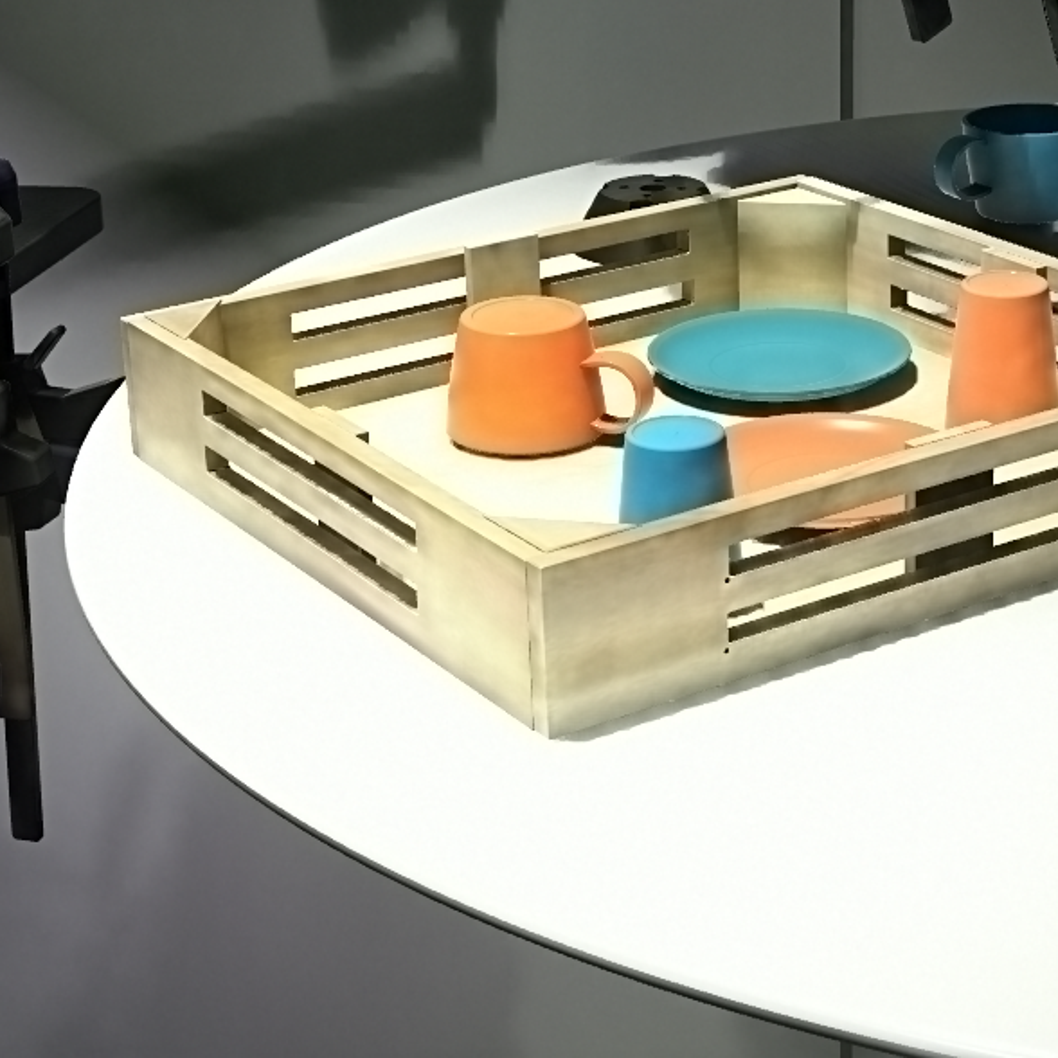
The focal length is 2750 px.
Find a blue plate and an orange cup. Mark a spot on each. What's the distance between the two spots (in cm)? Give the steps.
Blue plate: at (815, 353), depth ≈ 104.1 cm
Orange cup: at (508, 402), depth ≈ 95.5 cm
Difference in the image plane ≈ 11.6 cm
Depth difference = 104.1 − 95.5 = 8.6 cm
Straight-line distance = √(difference in the image plane² + depth difference²) = √(11.6² + 8.6²) = 14.4 cm
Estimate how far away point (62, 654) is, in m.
2.225
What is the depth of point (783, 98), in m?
1.848
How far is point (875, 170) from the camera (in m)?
1.314
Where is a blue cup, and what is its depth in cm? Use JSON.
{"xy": [1037, 164], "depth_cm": 119.9}
